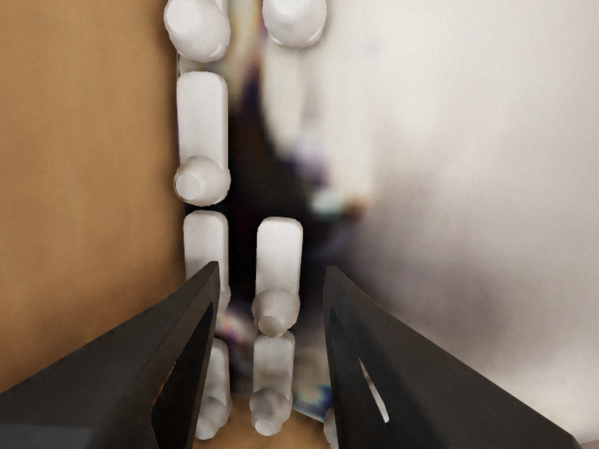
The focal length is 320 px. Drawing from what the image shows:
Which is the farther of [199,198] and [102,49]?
[199,198]

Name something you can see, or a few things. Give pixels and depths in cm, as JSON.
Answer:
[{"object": "small white knobbed bar", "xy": [282, 261], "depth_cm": 12.1}]

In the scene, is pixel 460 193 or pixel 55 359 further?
pixel 460 193

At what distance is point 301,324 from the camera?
0.139 meters

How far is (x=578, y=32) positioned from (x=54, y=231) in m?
0.150

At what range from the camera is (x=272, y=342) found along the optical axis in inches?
5.24

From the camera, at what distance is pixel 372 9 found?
0.102m

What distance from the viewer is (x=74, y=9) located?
6.9 cm

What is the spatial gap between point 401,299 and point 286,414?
7.1cm

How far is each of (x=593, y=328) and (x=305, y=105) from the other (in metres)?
0.130

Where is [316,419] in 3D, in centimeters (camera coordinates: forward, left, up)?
(16.3, -0.7, -9.9)

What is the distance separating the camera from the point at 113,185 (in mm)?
88

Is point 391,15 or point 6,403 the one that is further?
point 391,15

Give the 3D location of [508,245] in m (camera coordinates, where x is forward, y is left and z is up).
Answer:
(0.121, -0.071, -0.008)

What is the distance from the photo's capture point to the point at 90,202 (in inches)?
3.13

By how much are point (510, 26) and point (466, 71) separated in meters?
0.015

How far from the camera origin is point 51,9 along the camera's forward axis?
0.063m

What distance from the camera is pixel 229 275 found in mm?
136
